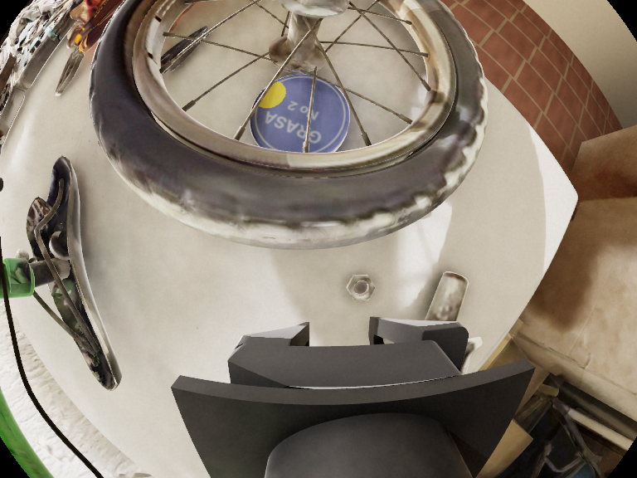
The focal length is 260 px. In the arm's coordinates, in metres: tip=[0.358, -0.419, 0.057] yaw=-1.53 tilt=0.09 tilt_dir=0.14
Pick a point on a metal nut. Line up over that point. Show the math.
Metal nut: at (362, 297)
Spot straight below the gripper: (336, 310)
Offset right in the image: about 0.020 m
Offset up in the image: about 0.012 m
Image right, in the arm's axes = (cos(yaw), sin(yaw)) = (cos(-1.53), sin(-1.53)) = (0.041, -0.999)
Image up, in the arm's axes = (-sin(yaw), cos(yaw)) = (0.999, 0.041)
Move = offset right * image right + offset up * image up = 0.020 * (0.041, -0.999) + 0.012 * (0.999, 0.041) = (0.013, -0.019) m
Goal = tip + move = (0.358, -0.419) + (0.013, -0.019) = (0.371, -0.438) m
Length of the move = sqrt(0.013^2 + (-0.019)^2) = 0.023 m
Lined up to begin with (within 0.02 m)? 0.023 >= 0.02, so no
